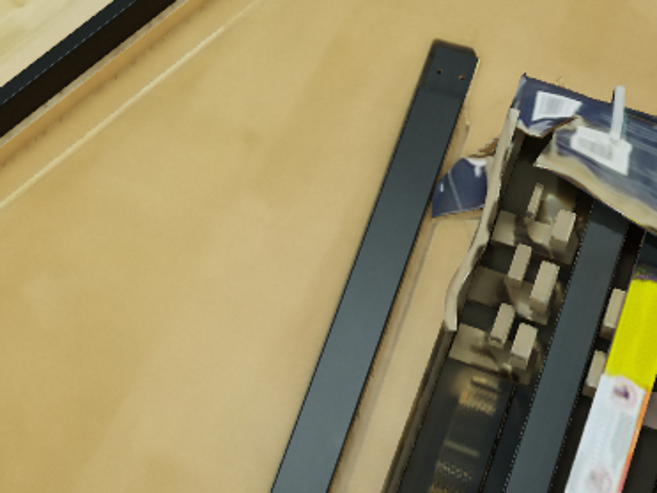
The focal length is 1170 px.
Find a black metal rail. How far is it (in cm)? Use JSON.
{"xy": [376, 254], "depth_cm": 136.6}
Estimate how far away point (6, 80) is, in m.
1.539
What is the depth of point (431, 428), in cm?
124.1
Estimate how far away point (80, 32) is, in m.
1.484
